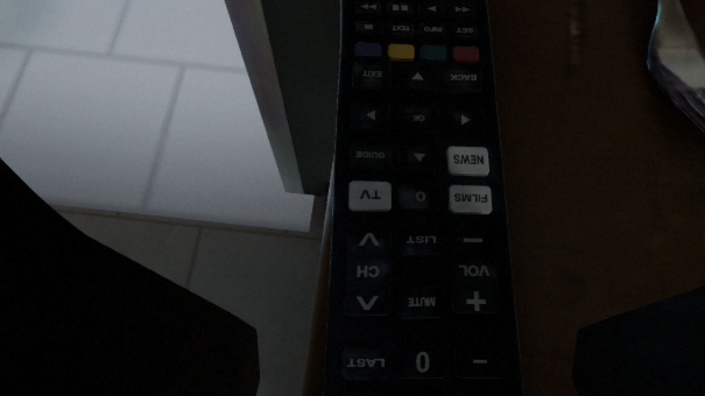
the black remote control offset from gripper (L/R): left by 0.3 centimeters
gripper translation to the fork: right by 9.7 centimeters, up by 3.9 centimeters, forward by 9.2 centimeters
side offset from the jaws to the spot at (508,25): right by 3.8 centimeters
the spot at (670,158) in-plane TCP correction: right by 8.3 centimeters, up by 1.4 centimeters
vertical aim offset for the black remote control, gripper frame: up by 2.0 centimeters
